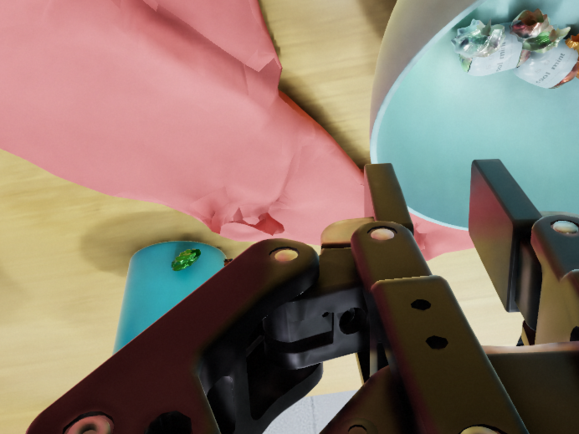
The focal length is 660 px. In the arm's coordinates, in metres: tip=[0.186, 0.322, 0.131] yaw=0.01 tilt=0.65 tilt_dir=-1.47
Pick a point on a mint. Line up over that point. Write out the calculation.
Mint: pixel (550, 74)
Going straight down, the gripper lands at: (395, 36)
Gap right in the picture ≈ 0.074 m
Gap up in the picture ≈ -0.063 m
Picture right, in the arm's axes = (cos(yaw), sin(yaw)) = (cos(0.01), sin(0.01)) = (1.000, 0.010)
Picture up, in the arm's axes = (-sin(yaw), cos(yaw)) = (-0.010, 1.000)
Move = gap right · picture right + gap up · picture up = 0.074 · (1.000, 0.010) + (-0.063) · (-0.010, 1.000) = (0.075, -0.062) m
New position = tip + move = (0.186, 0.322) + (0.075, -0.062) = (0.261, 0.260) m
Distance to move = √(0.075² + (-0.062)²) = 0.097 m
Lined up to begin with (within 0.02 m)? 0.097 ≥ 0.02, so no
